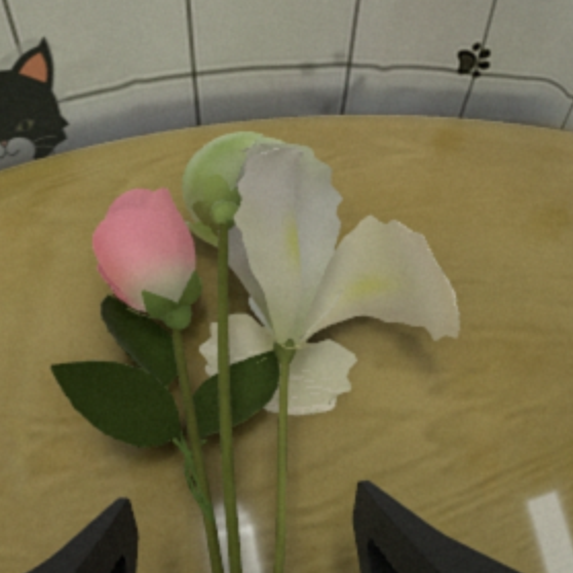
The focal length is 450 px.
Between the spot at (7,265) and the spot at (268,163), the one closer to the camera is the spot at (268,163).
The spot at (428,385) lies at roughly 19.3 centimeters from the camera.
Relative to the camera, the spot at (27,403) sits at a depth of 17.5 centimeters.
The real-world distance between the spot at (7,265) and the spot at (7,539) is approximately 15.3 centimeters.
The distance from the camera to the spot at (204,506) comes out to 14.0 centimeters.
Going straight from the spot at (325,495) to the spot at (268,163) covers 13.2 centimeters.
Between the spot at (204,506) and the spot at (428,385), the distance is 11.2 centimeters.
